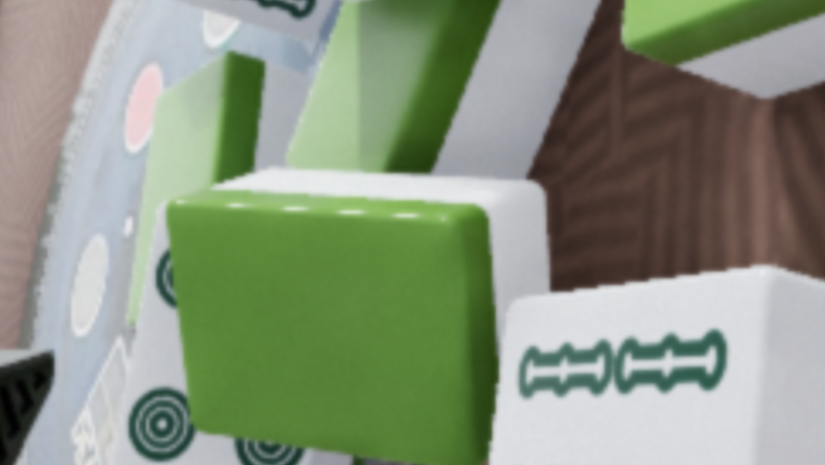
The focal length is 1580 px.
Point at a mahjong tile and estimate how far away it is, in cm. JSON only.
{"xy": [395, 307], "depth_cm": 21.1}
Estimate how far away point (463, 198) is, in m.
0.214
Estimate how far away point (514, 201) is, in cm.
21.6
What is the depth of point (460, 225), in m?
0.204
